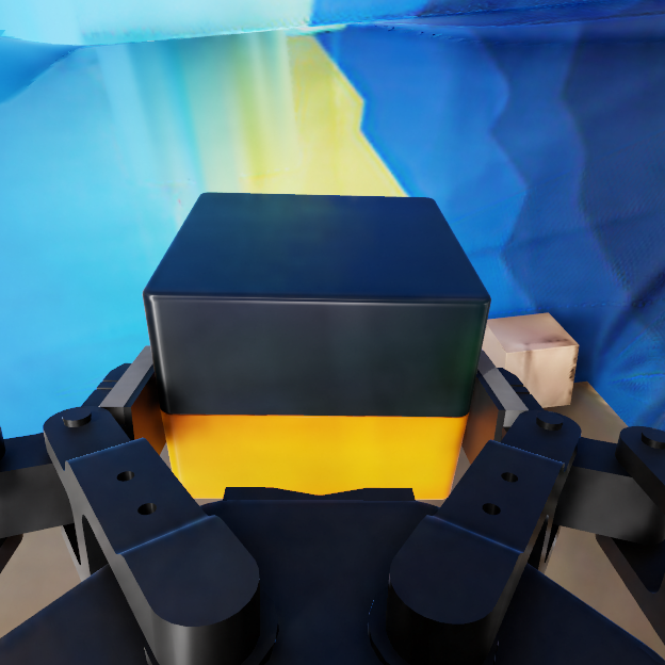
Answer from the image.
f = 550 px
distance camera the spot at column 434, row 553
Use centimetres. I'd estimate 6.4 cm.
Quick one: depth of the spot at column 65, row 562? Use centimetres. About 30.2 cm from the camera.
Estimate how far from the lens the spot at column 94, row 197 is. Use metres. Close to 0.339 m.
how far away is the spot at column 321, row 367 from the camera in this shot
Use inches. Around 4.9 in.
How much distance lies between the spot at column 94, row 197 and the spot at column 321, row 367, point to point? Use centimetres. I get 27.5 cm.
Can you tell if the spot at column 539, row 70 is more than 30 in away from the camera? No.
